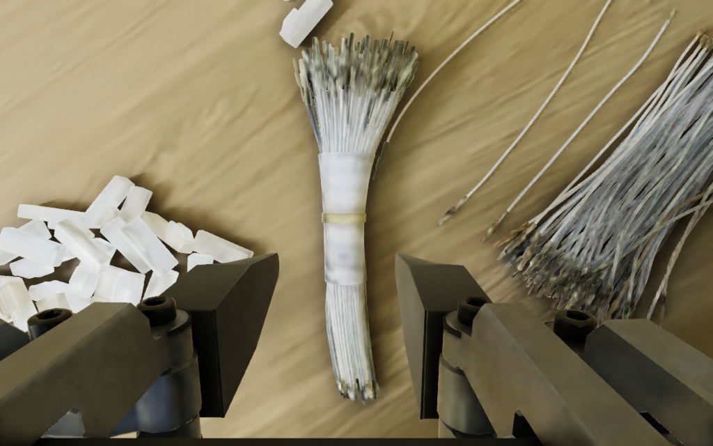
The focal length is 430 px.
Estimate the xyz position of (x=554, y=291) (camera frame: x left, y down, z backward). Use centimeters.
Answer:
(-8.7, 3.0, -19.0)

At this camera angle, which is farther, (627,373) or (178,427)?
(178,427)

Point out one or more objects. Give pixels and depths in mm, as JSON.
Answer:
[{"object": "white wire", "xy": [530, 268], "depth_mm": 183}, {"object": "white rectangular block", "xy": [142, 232], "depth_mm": 180}]

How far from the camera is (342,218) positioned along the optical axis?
0.18 metres

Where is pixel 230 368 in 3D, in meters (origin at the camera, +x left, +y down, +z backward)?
(0.023, 0.027, -0.080)

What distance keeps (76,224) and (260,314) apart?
5.05 inches

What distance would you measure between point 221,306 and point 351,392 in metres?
0.12

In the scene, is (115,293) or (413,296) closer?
(413,296)

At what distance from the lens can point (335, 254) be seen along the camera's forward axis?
0.18m

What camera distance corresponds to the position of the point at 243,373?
0.292ft

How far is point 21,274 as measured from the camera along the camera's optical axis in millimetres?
190

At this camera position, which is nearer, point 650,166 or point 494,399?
point 494,399

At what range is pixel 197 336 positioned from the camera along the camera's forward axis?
72 millimetres

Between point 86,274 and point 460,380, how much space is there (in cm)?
18.3

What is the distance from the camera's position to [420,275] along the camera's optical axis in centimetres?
8.9

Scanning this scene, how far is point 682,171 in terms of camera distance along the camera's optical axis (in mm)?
193

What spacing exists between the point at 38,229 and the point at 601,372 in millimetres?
222

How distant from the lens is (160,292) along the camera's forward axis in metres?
0.19
